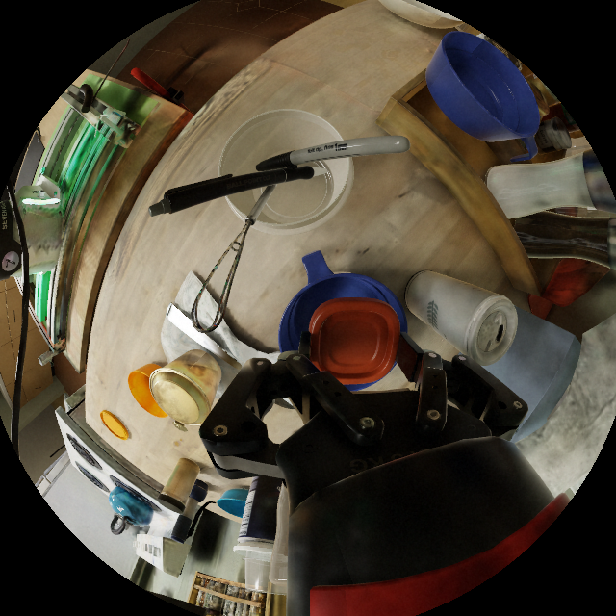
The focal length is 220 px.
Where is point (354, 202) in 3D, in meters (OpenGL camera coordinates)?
(0.043, 0.098, -0.190)

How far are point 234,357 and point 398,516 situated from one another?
8.59 inches

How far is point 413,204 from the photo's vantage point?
0.19 metres

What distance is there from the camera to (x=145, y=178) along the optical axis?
234 mm

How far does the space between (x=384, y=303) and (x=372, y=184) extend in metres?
0.12

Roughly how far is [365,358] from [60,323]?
0.60m

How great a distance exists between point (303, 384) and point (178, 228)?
0.675 feet

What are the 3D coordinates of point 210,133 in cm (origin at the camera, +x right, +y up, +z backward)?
(-10.1, 18.1, -16.8)

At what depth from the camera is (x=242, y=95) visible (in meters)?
0.15

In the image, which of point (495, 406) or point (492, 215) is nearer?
point (495, 406)

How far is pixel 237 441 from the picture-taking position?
0.06 m

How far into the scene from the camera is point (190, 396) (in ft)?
0.57

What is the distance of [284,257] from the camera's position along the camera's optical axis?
0.21 metres

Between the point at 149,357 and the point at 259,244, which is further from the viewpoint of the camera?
the point at 149,357

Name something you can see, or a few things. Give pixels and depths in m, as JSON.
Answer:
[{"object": "blue container", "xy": [464, 109], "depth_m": 0.088}, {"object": "white canister", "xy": [480, 334], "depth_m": 0.111}, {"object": "grey marker", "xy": [310, 156], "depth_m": 0.124}, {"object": "gold metallic cup", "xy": [178, 399], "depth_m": 0.174}]

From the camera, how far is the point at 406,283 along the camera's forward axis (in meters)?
0.21

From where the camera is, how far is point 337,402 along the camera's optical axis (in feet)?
0.25

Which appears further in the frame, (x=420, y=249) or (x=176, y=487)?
(x=176, y=487)
